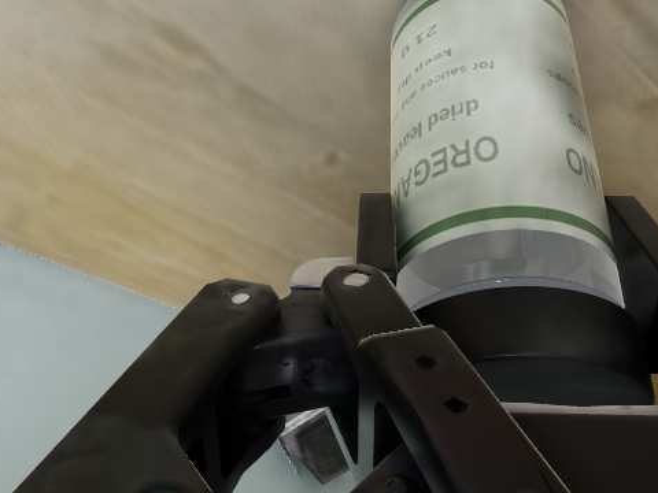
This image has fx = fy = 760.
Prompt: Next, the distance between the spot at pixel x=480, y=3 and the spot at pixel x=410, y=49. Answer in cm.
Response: Around 1.9 cm, point to point.

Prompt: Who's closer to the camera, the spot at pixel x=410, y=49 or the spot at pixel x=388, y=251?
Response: Pretty sure it's the spot at pixel x=388, y=251.

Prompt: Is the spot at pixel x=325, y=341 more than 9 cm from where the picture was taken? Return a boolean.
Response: True

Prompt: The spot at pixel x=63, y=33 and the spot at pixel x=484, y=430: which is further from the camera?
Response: That's the spot at pixel x=63, y=33.

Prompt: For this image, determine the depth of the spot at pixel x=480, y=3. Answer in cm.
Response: About 17.7 cm from the camera.

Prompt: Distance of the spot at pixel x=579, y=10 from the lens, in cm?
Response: It's roughly 20.2 cm from the lens.

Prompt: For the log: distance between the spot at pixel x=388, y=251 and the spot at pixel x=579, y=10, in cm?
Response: 10.4 cm or so.

